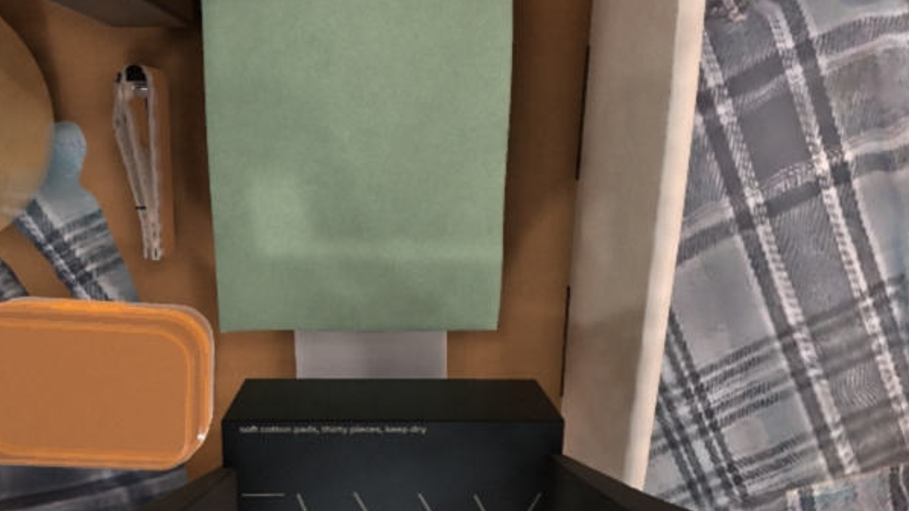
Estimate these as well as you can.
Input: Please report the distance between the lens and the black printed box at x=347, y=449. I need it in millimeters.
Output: That's 104 millimeters.
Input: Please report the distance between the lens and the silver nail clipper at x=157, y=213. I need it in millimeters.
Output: That's 139 millimeters.
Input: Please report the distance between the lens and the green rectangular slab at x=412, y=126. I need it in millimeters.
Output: That's 124 millimeters.
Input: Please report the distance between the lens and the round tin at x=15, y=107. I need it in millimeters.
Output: That's 126 millimeters.
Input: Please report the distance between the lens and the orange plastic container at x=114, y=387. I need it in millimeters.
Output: That's 137 millimeters.
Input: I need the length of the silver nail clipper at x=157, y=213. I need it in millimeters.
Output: 51 millimeters, roughly.
